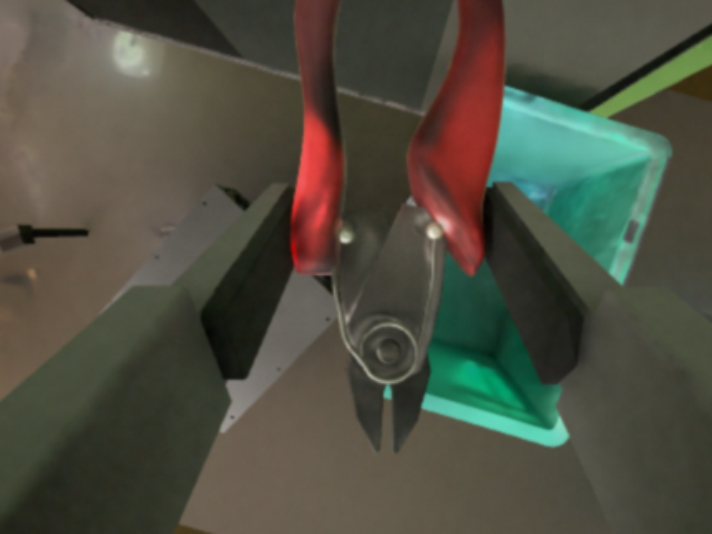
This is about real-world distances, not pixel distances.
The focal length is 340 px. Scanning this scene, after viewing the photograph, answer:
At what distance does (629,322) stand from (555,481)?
177.1 centimetres

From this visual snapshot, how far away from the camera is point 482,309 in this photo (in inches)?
21.06

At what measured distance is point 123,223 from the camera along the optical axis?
1.396m

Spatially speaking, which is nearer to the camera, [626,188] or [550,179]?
[626,188]

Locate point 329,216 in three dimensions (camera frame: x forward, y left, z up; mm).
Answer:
(69, 5, 10)

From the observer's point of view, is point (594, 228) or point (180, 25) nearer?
point (594, 228)

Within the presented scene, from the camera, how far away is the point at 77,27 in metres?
1.330

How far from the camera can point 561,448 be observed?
4.403 ft

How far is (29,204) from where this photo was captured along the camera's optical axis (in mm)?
1420

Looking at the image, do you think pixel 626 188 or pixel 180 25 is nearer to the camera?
pixel 626 188

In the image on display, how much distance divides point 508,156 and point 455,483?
1.423 metres

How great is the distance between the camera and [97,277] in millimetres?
1429

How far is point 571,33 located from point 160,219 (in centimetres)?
144.8

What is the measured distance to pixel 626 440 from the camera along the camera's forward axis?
0.108ft

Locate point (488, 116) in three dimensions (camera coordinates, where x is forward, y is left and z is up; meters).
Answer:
(0.071, -0.028, 0.031)

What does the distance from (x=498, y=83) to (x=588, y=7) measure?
0.263 m

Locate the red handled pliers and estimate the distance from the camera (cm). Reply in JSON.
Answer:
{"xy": [379, 310], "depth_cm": 7.0}

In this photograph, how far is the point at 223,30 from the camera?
1.558ft
